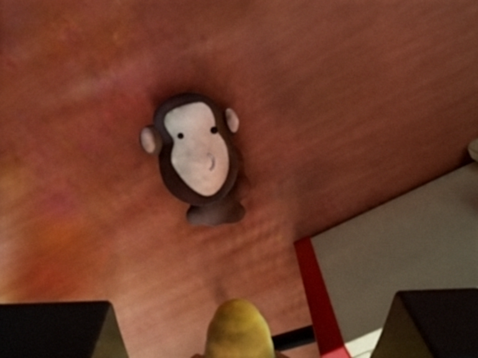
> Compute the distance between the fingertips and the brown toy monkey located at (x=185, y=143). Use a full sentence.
The straight-line distance between the gripper tips and the brown toy monkey located at (x=185, y=143) is 0.087 m.
